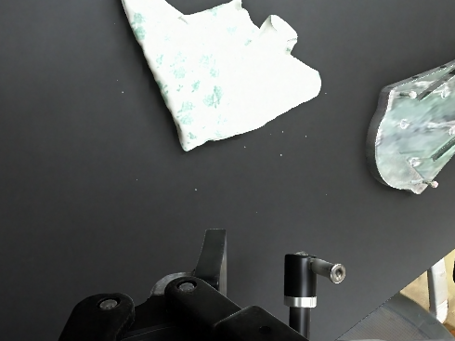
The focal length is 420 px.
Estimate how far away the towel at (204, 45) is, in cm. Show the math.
Real size ~ 15.0 cm
Endpoints: (150, 69), (276, 15)
Size in the image = sqrt((276 - 150)**2 + (69 - 15)**2) = 137 px
Distance = focal length * real size / size in the image = 420 * 15.0 / 137 = 46.0 cm
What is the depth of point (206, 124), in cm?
44.8
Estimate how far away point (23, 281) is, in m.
0.420
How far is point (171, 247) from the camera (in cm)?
49.7
